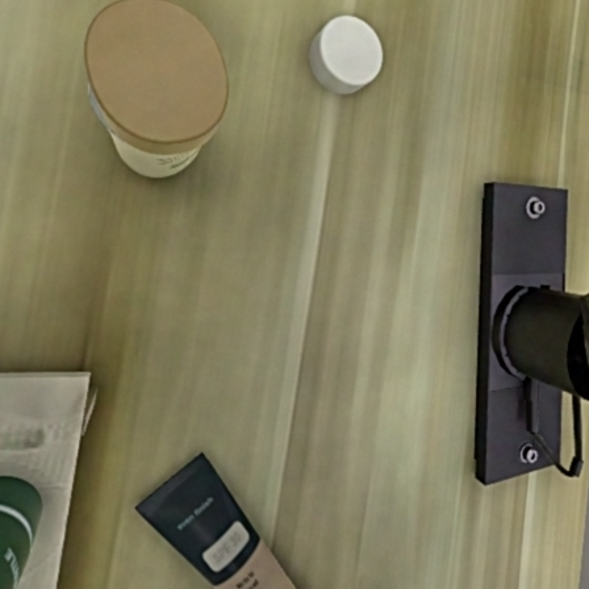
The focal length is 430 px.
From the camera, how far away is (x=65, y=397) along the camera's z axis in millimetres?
196

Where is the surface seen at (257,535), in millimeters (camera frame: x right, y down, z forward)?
(-11, 119, 265)

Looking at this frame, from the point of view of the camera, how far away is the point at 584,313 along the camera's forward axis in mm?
217

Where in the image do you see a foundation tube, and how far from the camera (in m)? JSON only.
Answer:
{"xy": [208, 530], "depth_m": 0.255}

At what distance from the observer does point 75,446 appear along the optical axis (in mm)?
201

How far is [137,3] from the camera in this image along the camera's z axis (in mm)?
111

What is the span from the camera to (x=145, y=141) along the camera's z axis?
0.12m

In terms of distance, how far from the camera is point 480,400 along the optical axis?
297 mm

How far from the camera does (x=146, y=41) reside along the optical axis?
0.373 feet

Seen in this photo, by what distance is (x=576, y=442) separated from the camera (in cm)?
29.8
